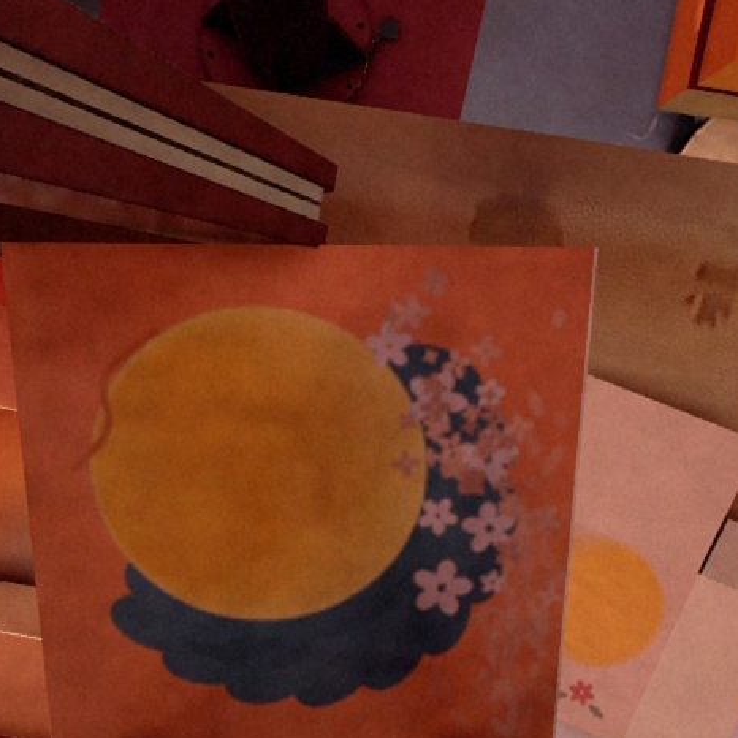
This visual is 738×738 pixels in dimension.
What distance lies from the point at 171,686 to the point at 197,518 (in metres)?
0.029

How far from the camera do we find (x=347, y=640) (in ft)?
0.227

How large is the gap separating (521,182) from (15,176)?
0.188 metres

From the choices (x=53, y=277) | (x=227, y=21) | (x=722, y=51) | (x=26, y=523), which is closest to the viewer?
(x=53, y=277)

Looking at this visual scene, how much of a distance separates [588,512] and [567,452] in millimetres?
151

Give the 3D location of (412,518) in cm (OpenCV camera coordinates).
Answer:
(0.6, 2.3, 6.7)

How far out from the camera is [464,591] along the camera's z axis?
0.069m

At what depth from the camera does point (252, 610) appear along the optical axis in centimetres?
6.7

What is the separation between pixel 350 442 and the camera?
64mm

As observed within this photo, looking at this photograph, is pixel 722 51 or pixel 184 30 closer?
pixel 184 30

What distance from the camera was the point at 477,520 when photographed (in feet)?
0.221

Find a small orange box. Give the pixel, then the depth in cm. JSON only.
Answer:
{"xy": [201, 596], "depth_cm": 6.7}

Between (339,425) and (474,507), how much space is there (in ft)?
0.080

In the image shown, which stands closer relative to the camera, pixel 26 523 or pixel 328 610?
pixel 328 610

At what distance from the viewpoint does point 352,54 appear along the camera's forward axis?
640 millimetres

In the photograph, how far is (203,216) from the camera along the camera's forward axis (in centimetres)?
4.8

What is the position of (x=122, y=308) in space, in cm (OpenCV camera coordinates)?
(-3.5, -0.9, 5.9)

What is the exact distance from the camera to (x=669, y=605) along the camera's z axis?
0.632 feet
